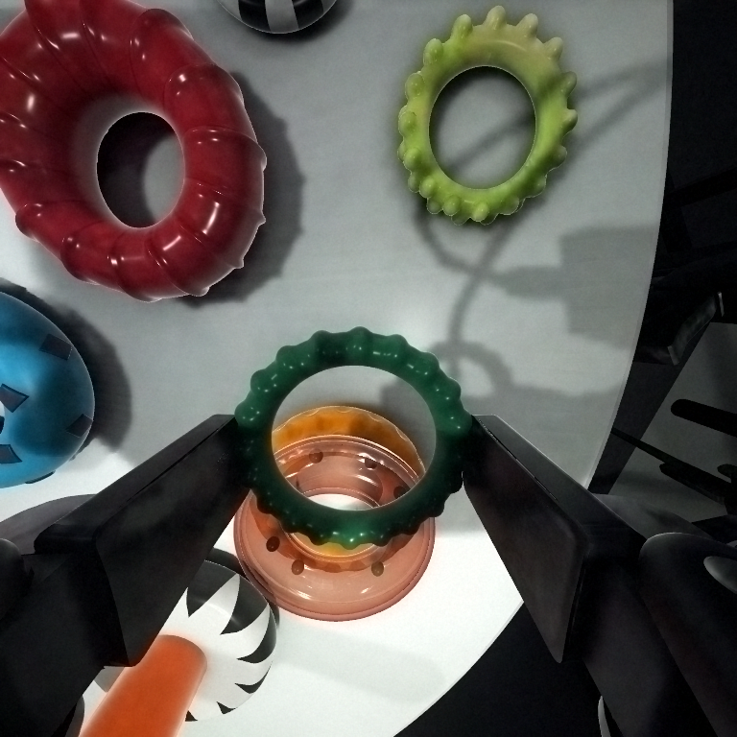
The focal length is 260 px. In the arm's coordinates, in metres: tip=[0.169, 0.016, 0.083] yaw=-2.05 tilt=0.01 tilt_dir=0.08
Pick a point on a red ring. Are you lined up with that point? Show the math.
Red ring: at (88, 55)
Going straight down, the gripper lands at: (361, 383)
Offset right in the image: about -0.084 m
Offset up in the image: about 0.113 m
Image right, in the arm's axes = (cos(yaw), sin(yaw)) = (cos(-2.05), sin(-2.05)) = (-0.461, -0.887)
Image up, in the arm's axes = (-sin(yaw), cos(yaw)) = (0.887, -0.461)
Move = offset right * image right + offset up * image up = -0.084 * (-0.461, -0.887) + 0.113 * (0.887, -0.461) = (0.139, 0.022) m
Target = tip + move = (0.169, 0.016) + (0.139, 0.022) = (0.308, 0.038) m
Distance to move = sqrt(0.139^2 + 0.022^2) = 0.141 m
Lined up (within 0.02 m)? 0.141 >= 0.02, so no
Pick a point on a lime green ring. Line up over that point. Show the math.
Lime green ring: at (553, 119)
Going straight down, the gripper lands at: (361, 383)
Offset right in the image: about 0.073 m
Offset up in the image: about 0.105 m
Image right, in the arm's axes = (cos(yaw), sin(yaw)) = (cos(-2.05), sin(-2.05)) = (-0.461, -0.887)
Image up, in the arm's axes = (-sin(yaw), cos(yaw)) = (0.887, -0.461)
Move = offset right * image right + offset up * image up = 0.073 * (-0.461, -0.887) + 0.105 * (0.887, -0.461) = (0.059, -0.113) m
Target = tip + move = (0.169, 0.016) + (0.059, -0.113) = (0.228, -0.097) m
Distance to move = sqrt(0.059^2 + (-0.113)^2) = 0.127 m
Lined up to begin with (within 0.02 m)? 0.127 >= 0.02, so no
